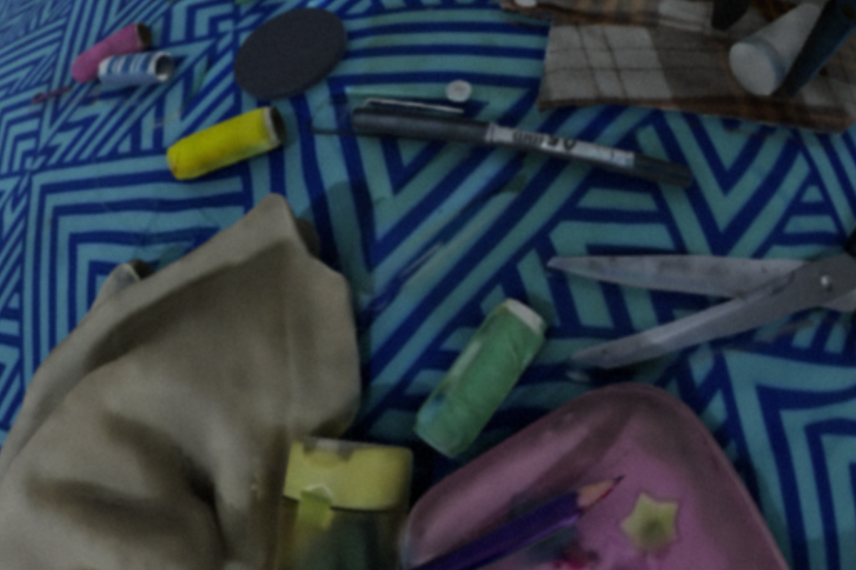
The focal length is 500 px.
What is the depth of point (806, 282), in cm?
16.1
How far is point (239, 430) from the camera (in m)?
0.157
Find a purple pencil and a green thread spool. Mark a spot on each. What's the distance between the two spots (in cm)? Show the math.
Purple pencil: pixel (506, 534), depth ≈ 11.7 cm
Green thread spool: pixel (473, 380), depth ≈ 16.2 cm
Gap in the image plane ≈ 3.5 cm
Depth gap = 16.2 - 11.7 = 4.5 cm
Distance = sqrt(gap in the image plane^2 + depth gap^2) = sqrt(3.5^2 + 4.5^2) = 5.7 cm
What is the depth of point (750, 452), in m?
0.159
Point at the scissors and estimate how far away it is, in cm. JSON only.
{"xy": [773, 282], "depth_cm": 16.4}
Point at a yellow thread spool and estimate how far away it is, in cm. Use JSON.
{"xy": [202, 154], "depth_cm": 20.7}
